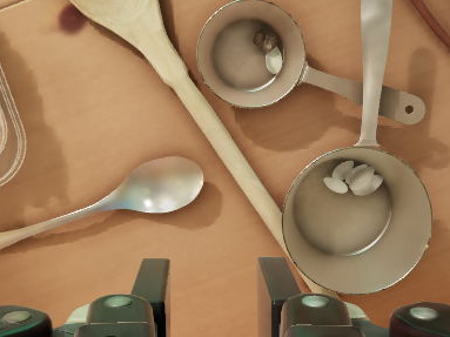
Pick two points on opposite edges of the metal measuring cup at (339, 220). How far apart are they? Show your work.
Actual size ≈ 8.3 cm
Endpoints: (282, 220), (432, 220)
Size in the image = 432 - 282 = 150 px
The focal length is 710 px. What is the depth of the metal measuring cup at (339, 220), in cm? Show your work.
Depth = focal length · actual size / size in the image = 710 · 8.3 / 150 = 39.3 cm
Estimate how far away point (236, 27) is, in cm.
42.7
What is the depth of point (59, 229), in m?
0.439
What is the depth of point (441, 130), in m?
0.434
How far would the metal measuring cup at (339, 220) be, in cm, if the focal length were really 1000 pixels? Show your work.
Depth = focal length · actual size / size in the image = 1000 · 8.3 / 150 = 55.3 cm
